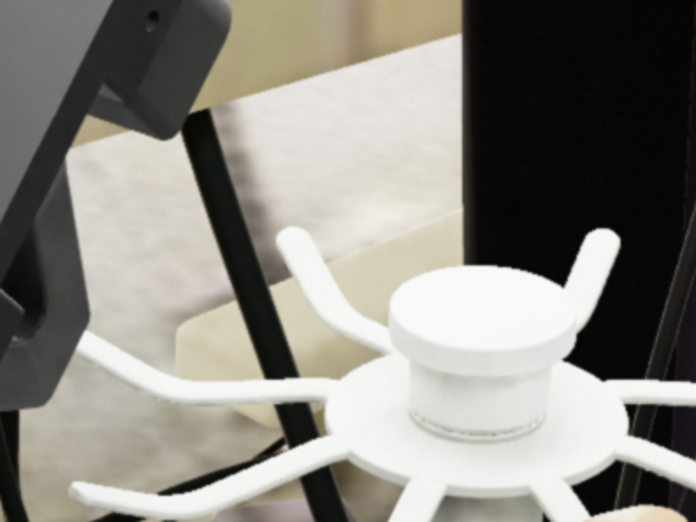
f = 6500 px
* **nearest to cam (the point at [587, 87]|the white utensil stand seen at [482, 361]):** white utensil stand seen at [482, 361]
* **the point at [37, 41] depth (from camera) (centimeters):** 73
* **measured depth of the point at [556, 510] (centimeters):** 85
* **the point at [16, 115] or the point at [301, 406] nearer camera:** point at [16, 115]
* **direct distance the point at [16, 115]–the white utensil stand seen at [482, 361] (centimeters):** 13
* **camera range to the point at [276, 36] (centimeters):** 262
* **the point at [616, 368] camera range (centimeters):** 256
